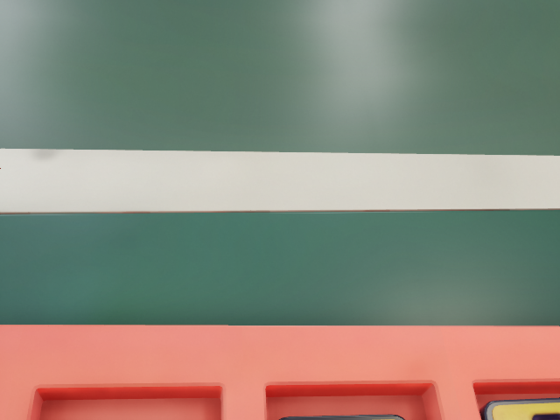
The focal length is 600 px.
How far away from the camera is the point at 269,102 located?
1.078 ft

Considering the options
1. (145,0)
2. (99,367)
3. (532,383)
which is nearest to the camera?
(99,367)

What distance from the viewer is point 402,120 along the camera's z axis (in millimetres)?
335

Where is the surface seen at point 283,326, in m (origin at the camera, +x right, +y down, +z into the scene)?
(0.001, 0.043, 0.219)

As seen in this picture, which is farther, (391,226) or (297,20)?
(297,20)

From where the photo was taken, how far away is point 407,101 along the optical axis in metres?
0.345

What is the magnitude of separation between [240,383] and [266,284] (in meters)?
0.062

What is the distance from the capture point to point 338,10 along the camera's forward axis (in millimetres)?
386

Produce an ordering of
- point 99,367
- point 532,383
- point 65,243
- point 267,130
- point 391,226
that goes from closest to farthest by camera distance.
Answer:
point 99,367 < point 532,383 < point 65,243 < point 391,226 < point 267,130

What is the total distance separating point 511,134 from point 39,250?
0.256 meters

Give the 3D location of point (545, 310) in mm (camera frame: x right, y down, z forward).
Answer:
(120, 45, 272)

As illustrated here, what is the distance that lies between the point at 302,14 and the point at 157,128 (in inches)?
5.22

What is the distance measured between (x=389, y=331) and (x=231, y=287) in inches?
2.79

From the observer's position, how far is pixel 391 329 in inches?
8.85

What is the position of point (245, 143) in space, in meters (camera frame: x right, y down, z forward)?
(-0.018, -0.034, 0.309)

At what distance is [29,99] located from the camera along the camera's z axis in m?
0.306

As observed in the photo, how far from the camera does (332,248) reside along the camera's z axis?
10.83 inches

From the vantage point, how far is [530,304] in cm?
27.3

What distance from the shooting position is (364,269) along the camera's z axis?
27.1 cm

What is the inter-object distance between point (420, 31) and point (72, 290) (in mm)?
268

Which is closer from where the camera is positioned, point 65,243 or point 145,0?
point 65,243

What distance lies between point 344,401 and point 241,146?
5.57 inches

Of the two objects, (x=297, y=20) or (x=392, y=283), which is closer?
(x=392, y=283)
